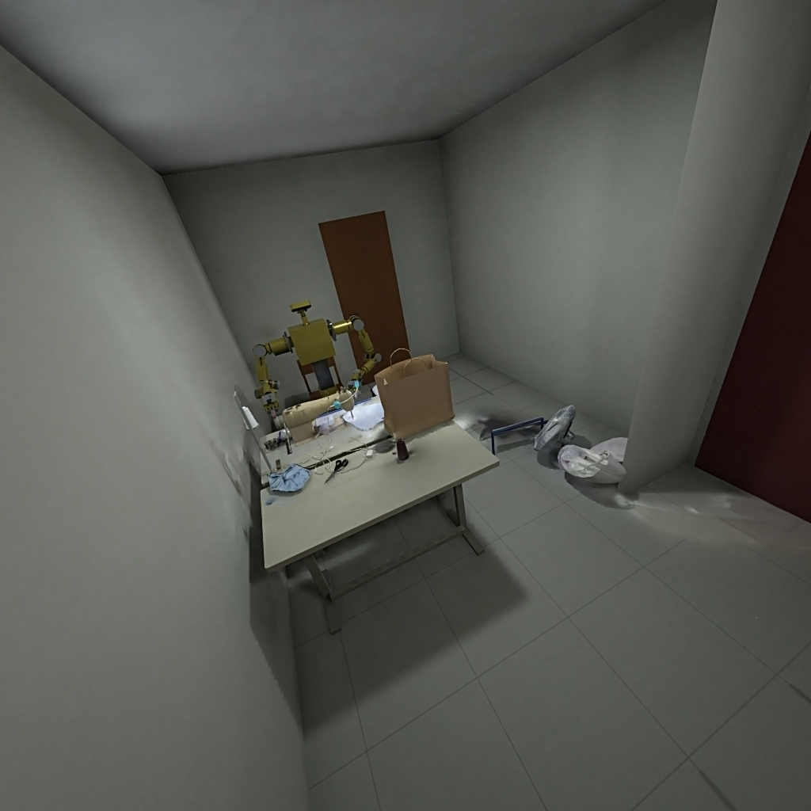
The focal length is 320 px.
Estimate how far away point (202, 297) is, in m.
2.850
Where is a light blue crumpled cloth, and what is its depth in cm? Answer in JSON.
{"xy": [295, 477], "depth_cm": 178.3}
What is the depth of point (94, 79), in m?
1.393
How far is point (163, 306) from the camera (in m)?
1.759
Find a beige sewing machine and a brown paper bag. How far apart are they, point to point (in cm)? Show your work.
Beige sewing machine: at (304, 413), depth: about 208.1 cm
Brown paper bag: at (402, 398), depth: about 186.3 cm
Gap across the image: about 64.2 cm
Depth gap = 208.1 - 186.3 = 21.8 cm
Straight-line distance = sqrt(gap across the image^2 + depth gap^2) = sqrt(64.2^2 + 21.8^2) = 67.8 cm
